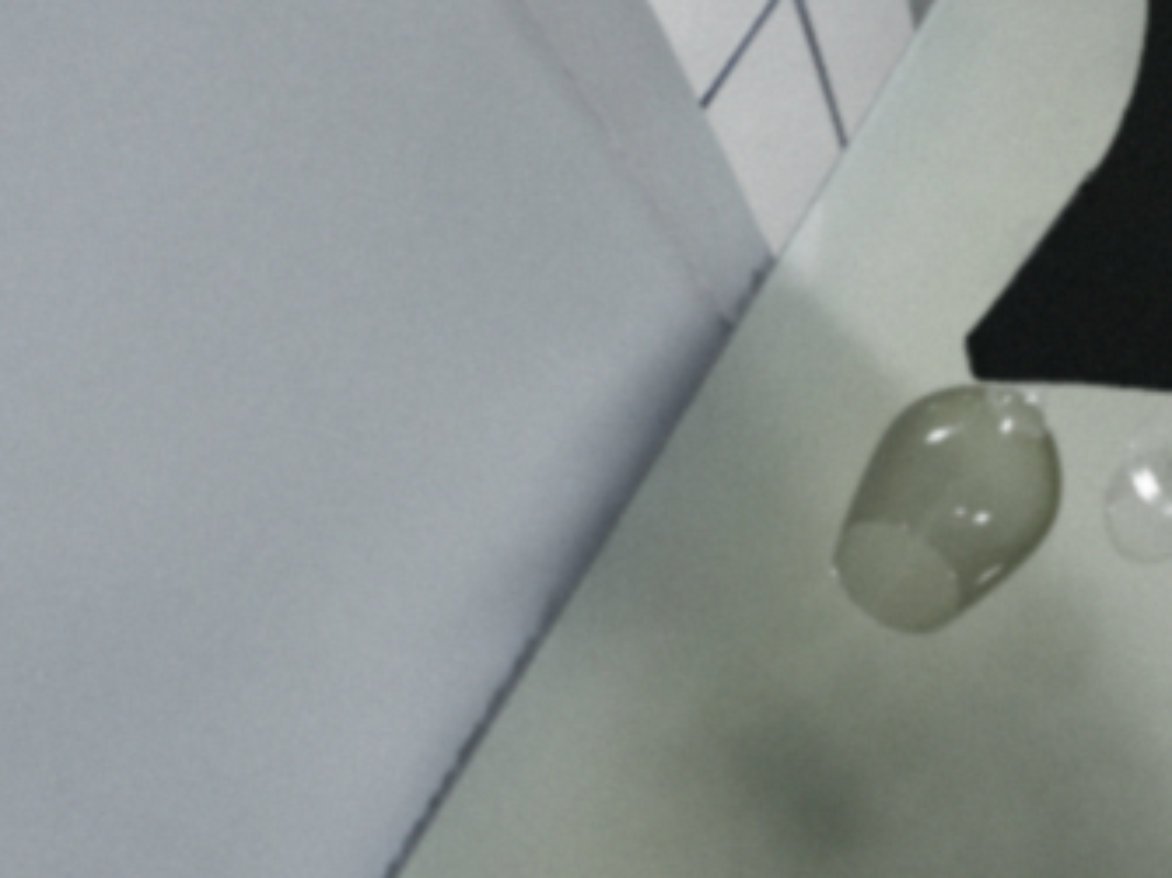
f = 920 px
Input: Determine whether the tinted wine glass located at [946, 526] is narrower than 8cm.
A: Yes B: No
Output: A
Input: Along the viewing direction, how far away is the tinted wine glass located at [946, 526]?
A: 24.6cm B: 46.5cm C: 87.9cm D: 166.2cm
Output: A
